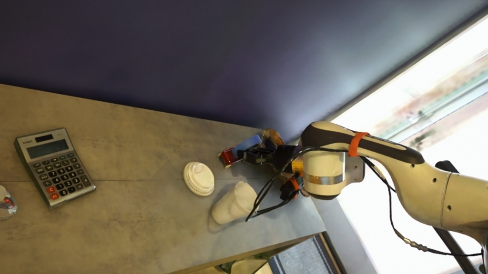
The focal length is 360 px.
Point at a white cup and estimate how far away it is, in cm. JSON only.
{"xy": [239, 198], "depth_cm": 96.9}
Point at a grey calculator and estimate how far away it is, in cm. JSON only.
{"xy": [59, 180], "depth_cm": 67.9}
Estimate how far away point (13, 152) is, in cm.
66.3
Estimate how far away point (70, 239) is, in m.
0.649
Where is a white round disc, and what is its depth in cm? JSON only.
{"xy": [189, 184], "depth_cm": 93.5}
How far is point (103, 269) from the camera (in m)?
0.663
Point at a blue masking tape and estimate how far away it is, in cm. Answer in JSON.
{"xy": [255, 141], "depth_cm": 104.3}
